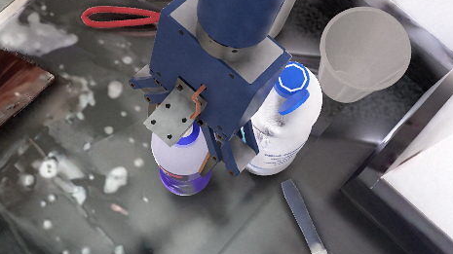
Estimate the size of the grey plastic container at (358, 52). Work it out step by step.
Physical size ≈ 10.0 cm
Edges: (364, 6), (364, 96)
Size in the image = 96 - 6 = 90 px
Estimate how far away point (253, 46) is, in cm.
36.4
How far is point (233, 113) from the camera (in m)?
0.401
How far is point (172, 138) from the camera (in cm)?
42.5
